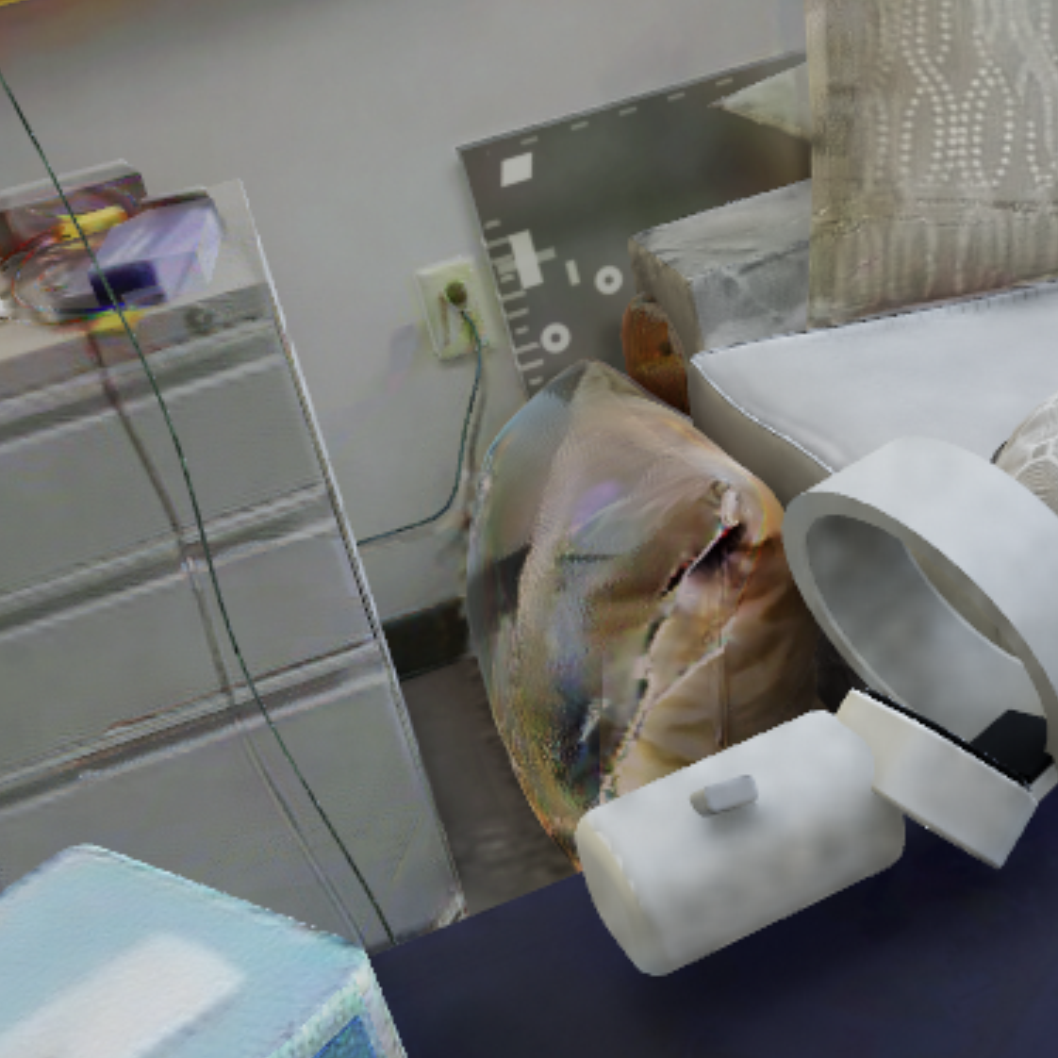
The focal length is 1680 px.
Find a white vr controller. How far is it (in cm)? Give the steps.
Pixel: (708, 875)
Opposite edges: (727, 944), (1028, 489)
Span in the image = √((1028 - 727)² + (944 - 489)²) = 546 px
Real span ≈ 12.0 cm
Depth = focal length · real span / span in the image = 1680 · 12.0 / 546 = 36.9 cm
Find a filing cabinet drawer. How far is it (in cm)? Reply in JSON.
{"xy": [108, 454], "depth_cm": 136.6}
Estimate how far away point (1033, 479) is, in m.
0.986
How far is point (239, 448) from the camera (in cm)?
139.2
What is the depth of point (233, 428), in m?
1.385
